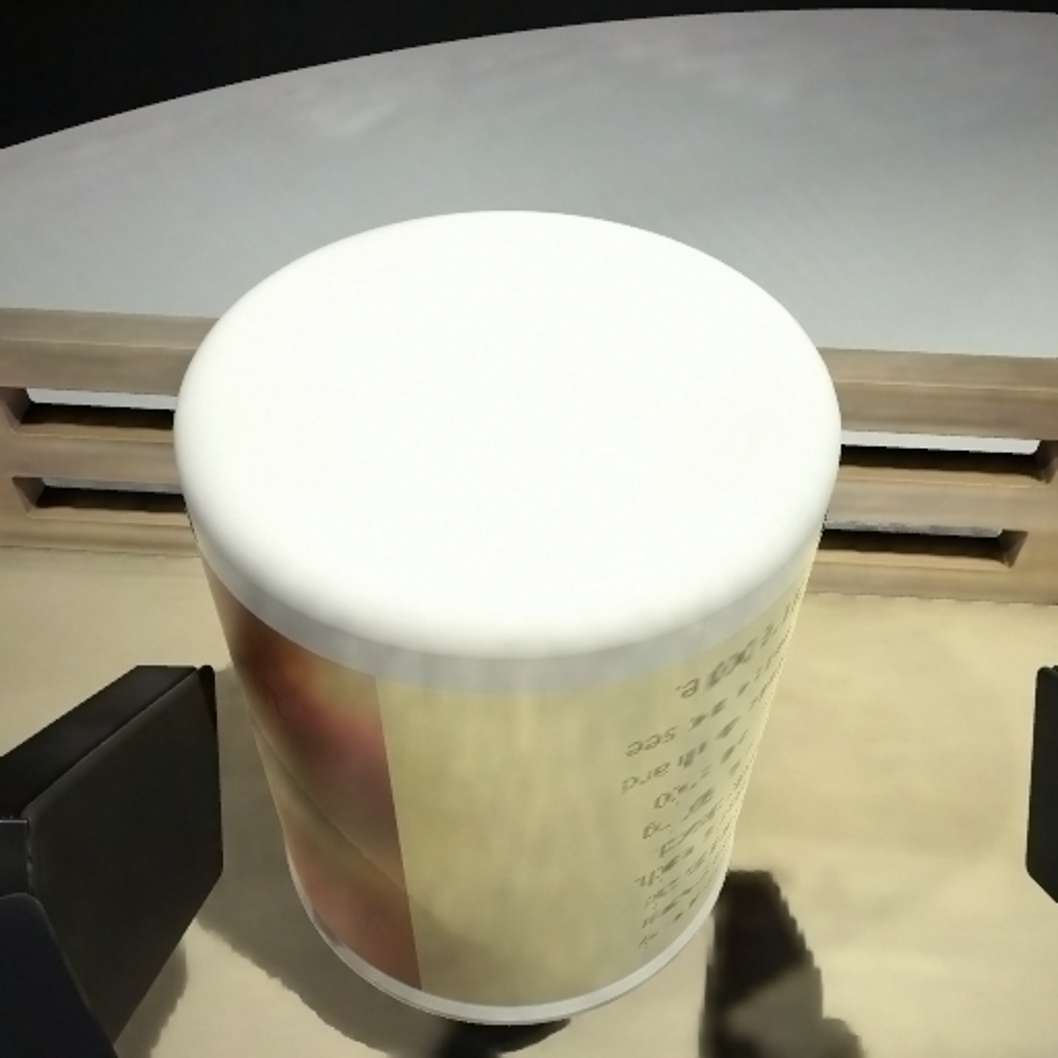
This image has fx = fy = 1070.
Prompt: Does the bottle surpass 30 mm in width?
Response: yep

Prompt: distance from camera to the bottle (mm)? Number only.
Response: 72

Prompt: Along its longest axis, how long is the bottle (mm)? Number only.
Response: 82

